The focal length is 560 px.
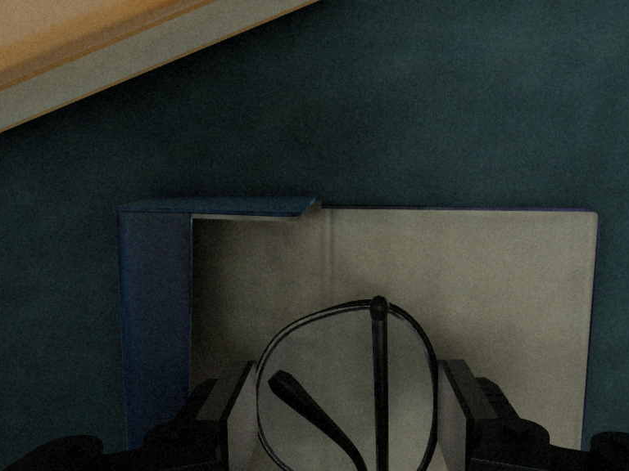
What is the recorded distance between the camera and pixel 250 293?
0.183 meters

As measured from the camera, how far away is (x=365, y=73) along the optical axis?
0.562ft

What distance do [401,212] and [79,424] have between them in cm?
13.1

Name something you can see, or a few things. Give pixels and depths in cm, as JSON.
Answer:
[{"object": "black eyeglasses", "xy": [391, 413], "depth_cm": 15.1}]

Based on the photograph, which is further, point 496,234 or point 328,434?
point 496,234

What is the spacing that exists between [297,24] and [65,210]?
9.4 cm

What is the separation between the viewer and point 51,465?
0.098 meters

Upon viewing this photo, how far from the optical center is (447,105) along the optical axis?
0.559ft

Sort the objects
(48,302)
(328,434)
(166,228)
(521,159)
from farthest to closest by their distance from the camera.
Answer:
(48,302) > (521,159) > (166,228) > (328,434)

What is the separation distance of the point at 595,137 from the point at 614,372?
0.076m

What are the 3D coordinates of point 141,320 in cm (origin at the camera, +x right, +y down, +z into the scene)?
(-4.5, 2.2, 15.2)

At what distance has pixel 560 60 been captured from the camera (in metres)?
0.165

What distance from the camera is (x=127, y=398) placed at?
15.6cm

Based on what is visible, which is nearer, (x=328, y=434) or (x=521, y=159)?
(x=328, y=434)

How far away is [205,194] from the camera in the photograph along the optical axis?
18.2cm

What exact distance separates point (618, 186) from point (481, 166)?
0.142ft

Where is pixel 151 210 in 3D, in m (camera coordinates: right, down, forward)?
(-0.041, -0.006, 0.147)

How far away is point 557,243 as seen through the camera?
0.171 meters
